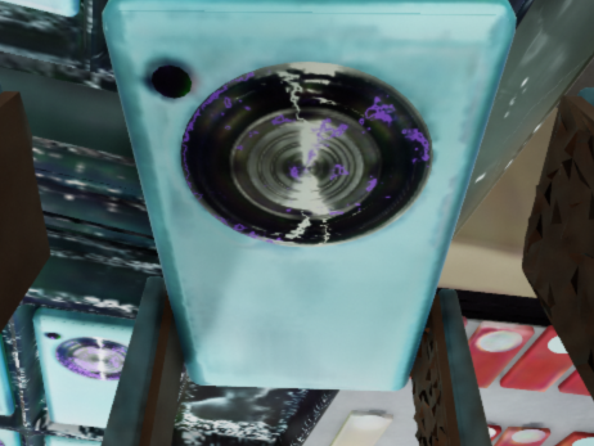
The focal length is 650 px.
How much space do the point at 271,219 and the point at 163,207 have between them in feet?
0.062

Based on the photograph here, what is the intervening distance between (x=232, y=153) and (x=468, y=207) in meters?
0.245

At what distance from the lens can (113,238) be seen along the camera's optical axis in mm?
282

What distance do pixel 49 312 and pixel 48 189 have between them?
5.5 centimetres

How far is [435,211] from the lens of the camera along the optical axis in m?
0.111

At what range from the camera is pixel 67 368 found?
294 mm

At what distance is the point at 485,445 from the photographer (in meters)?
0.121

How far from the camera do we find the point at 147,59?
0.292 feet

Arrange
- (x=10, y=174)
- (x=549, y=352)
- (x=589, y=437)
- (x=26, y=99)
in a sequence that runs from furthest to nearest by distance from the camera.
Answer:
1. (x=589, y=437)
2. (x=549, y=352)
3. (x=26, y=99)
4. (x=10, y=174)

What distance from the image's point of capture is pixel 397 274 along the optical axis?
12.4 centimetres

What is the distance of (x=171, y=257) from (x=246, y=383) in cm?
5.1

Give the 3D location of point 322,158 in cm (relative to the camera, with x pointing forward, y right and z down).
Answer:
(10.2, 0.4, -1.0)

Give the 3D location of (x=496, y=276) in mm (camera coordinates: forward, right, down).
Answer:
(709, 217, 59)

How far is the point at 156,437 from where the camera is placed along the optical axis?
125mm

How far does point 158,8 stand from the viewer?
0.279ft

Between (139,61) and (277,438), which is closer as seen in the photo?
(139,61)

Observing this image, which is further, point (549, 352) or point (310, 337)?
point (549, 352)

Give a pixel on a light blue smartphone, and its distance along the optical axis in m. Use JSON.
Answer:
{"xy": [244, 174], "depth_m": 0.105}
